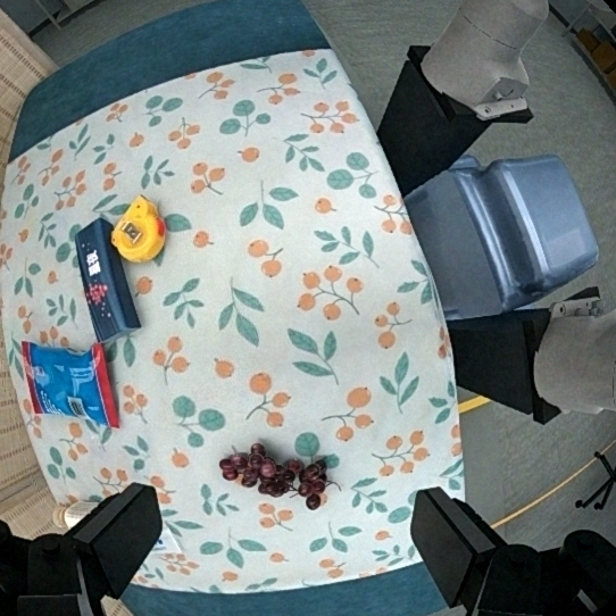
the yellow tape measure at column 142, row 240 camera depth: 323 mm
the dark blue box at column 103, row 299 camera distance: 309 mm
distance from camera to pixel column 25, row 140: 354 mm
